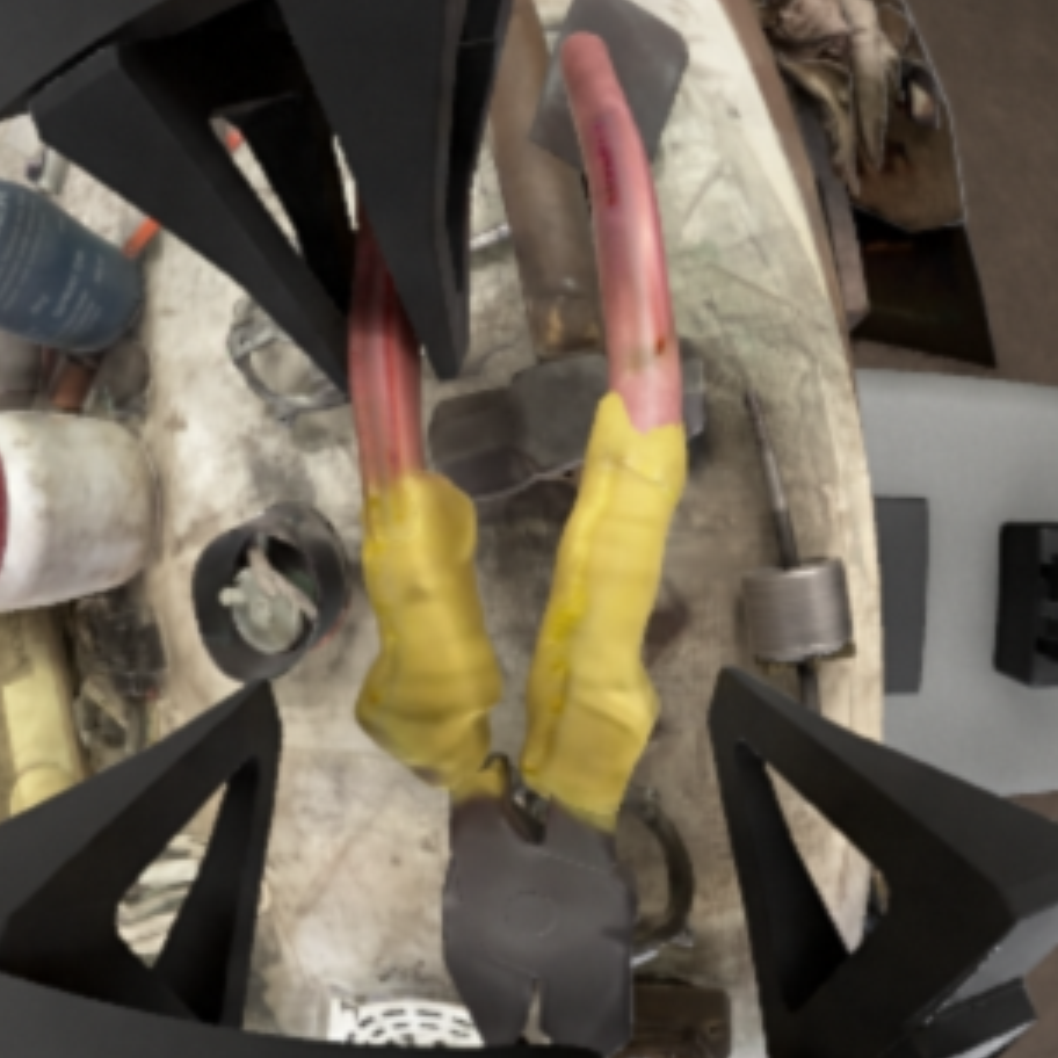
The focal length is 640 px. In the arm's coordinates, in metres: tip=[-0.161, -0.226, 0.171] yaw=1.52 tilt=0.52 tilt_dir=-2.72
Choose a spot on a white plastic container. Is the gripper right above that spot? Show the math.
White plastic container: pixel (88, 534)
Spot straight below the gripper: (583, 601)
Error right in the picture ≈ -0.227 m
Error up in the picture ≈ 0.041 m
Picture right, in the arm's axes = (cos(yaw), sin(yaw)) = (cos(1.52), sin(1.52)) = (0.051, 0.999)
Picture up, in the arm's axes = (-sin(yaw), cos(yaw)) = (-0.999, 0.051)
Move = error right × picture right + error up × picture up = -0.227 × (0.051, 0.999) + 0.041 × (-0.999, 0.051) = (-0.053, -0.225) m
Goal = tip + move = (-0.161, -0.226) + (-0.053, -0.225) = (-0.214, -0.451) m
Distance to move = √((-0.053)² + (-0.225)²) = 0.231 m
Lined up (within 0.02 m)? 0.231 ≥ 0.02, so no
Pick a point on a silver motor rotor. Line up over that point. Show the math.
Silver motor rotor: pixel (784, 621)
Spot straight below the gripper: (583, 601)
Error right in the picture ≈ 0.078 m
Error up in the picture ≈ -0.002 m
Picture right, in the arm's axes = (cos(yaw), sin(yaw)) = (cos(1.52), sin(1.52)) = (0.051, 0.999)
Picture up, in the arm's axes = (-sin(yaw), cos(yaw)) = (-0.999, 0.051)
Move = error right × picture right + error up × picture up = 0.078 × (0.051, 0.999) + (-0.002) × (-0.999, 0.051) = (0.006, 0.078) m
Goal = tip + move = (-0.161, -0.226) + (0.006, 0.078) = (-0.155, -0.148) m
Distance to move = √(0.006² + 0.078²) = 0.078 m
Lined up before the move (within 0.02 m)? 0.078 ≥ 0.02, so no
